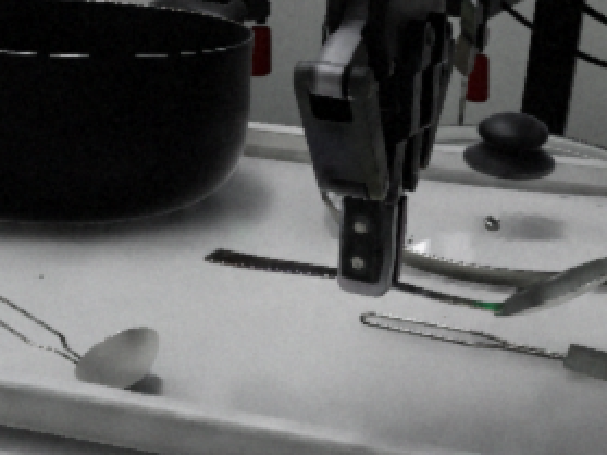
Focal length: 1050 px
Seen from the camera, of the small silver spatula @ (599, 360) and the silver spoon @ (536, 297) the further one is the small silver spatula.
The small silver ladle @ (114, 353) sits 0.43 m from the camera.
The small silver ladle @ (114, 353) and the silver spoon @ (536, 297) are 0.17 m apart.
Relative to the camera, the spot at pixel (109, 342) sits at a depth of 0.43 m.
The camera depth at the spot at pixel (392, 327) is 0.51 m.
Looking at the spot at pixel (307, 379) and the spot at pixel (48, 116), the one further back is the spot at pixel (48, 116).
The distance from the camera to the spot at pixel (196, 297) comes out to 0.54 m.
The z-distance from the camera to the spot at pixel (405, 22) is 0.37 m.
